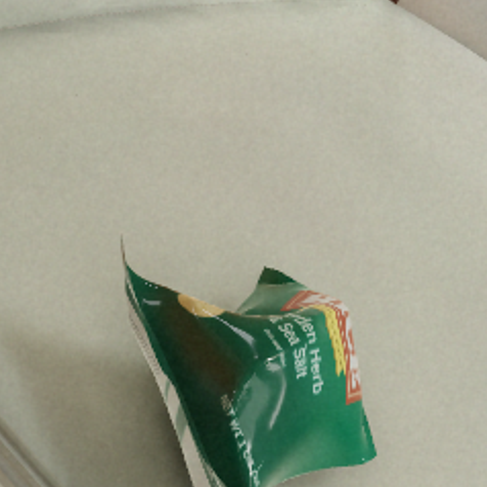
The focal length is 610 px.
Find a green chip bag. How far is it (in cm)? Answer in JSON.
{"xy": [242, 397], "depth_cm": 21.8}
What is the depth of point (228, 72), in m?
0.60
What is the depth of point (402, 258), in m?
0.46
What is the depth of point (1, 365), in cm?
27.1
